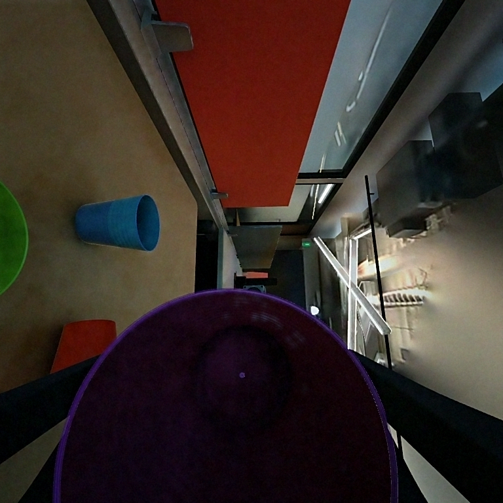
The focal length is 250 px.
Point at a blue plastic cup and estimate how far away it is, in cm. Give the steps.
Pixel: (116, 216)
Edges: (117, 199), (117, 247)
Span in pixels = 247 - 199 = 48 px
True span ≈ 6.2 cm
Depth = focal length × true span / span in pixels = 250 × 6.2 / 48 = 32.3 cm
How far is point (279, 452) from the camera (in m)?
0.10
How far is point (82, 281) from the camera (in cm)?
32.3
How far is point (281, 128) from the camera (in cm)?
64.5
